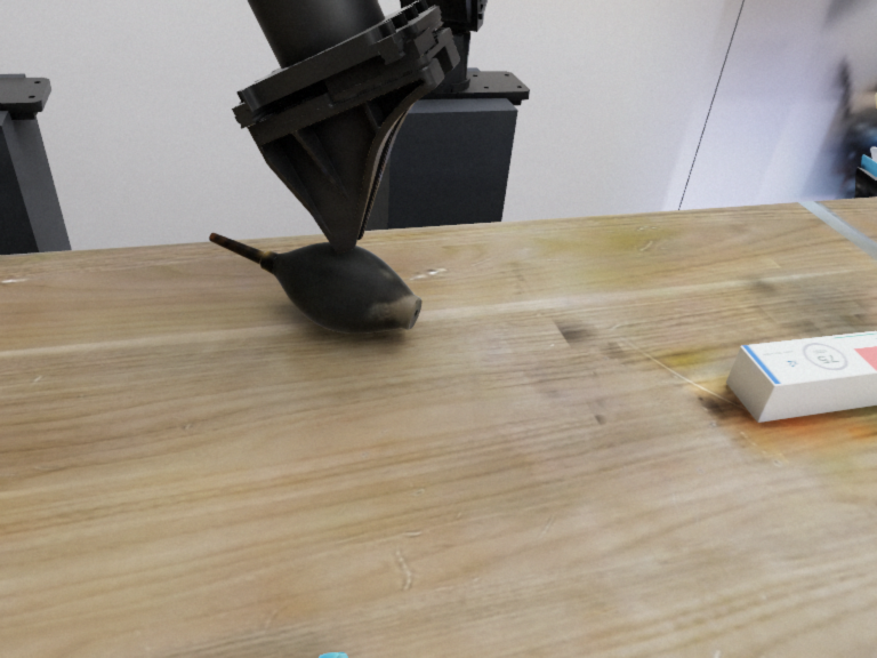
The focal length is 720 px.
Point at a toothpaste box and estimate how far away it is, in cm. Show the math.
Pixel: (841, 382)
Edges: (799, 339), (808, 415)
Size in the image = √((808 - 799)² + (415 - 339)²) = 77 px
Real size ≈ 4.5 cm
Distance from the camera = focal length × real size / size in the image = 720 × 4.5 / 77 = 42.1 cm
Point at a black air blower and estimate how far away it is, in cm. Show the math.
Pixel: (335, 293)
Edges: (309, 319), (318, 243)
Size in the image = √((318 - 309)² + (319 - 243)²) = 77 px
Real size ≈ 4.6 cm
Distance from the camera = focal length × real size / size in the image = 720 × 4.6 / 77 = 43.0 cm
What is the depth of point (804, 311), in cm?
50.8
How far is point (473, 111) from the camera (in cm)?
77.1
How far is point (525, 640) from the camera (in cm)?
29.6
